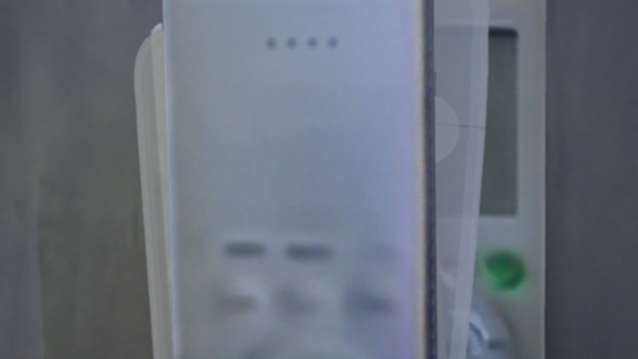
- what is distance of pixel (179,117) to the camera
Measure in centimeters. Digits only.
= 9.8
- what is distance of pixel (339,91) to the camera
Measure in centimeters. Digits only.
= 9.9
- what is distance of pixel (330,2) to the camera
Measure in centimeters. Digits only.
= 9.8
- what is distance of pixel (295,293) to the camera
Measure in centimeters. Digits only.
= 10.0
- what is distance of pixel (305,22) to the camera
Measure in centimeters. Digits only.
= 9.8
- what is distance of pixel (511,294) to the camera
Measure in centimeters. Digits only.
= 14.8
